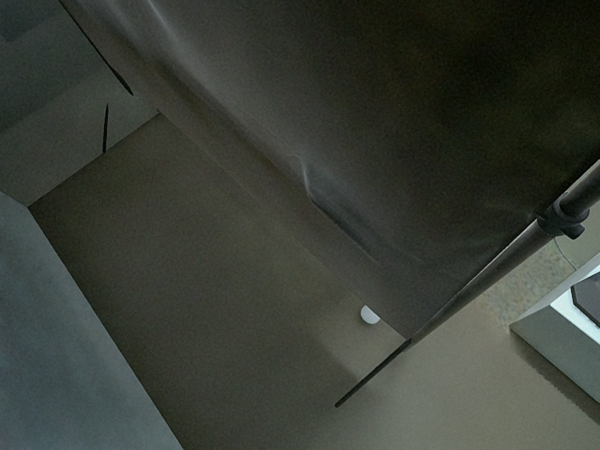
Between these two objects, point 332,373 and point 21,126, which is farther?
point 21,126

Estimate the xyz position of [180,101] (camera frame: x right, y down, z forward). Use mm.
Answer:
(-328, -339, 1075)

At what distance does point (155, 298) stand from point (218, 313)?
10.81 inches

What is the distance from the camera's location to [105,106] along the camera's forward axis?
5.769ft

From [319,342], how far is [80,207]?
1246 millimetres

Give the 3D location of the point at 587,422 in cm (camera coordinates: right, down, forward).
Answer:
(90.8, 62.4, 123.4)

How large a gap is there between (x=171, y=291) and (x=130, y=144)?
2.653 ft

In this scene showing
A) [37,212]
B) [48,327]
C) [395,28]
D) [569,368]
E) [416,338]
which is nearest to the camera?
[395,28]

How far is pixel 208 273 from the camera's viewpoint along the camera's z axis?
5.198 ft

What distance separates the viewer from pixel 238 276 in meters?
1.566

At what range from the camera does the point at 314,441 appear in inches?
50.92

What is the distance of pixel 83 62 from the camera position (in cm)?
157.2

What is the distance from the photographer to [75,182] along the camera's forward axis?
1854 mm

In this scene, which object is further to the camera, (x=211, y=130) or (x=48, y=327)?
(x=48, y=327)

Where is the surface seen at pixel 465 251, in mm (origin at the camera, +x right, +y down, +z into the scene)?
(196, 32, 463)

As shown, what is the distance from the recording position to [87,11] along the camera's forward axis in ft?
3.616

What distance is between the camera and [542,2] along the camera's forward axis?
21.0 centimetres

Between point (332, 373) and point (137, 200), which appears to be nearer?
point (332, 373)

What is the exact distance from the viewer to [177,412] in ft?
4.513

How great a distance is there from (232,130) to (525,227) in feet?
2.116

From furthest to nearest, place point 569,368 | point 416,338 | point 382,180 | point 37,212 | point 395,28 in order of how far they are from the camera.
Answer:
point 37,212 > point 569,368 > point 416,338 > point 382,180 > point 395,28

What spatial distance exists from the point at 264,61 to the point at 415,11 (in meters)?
0.260

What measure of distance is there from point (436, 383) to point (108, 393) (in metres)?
1.050
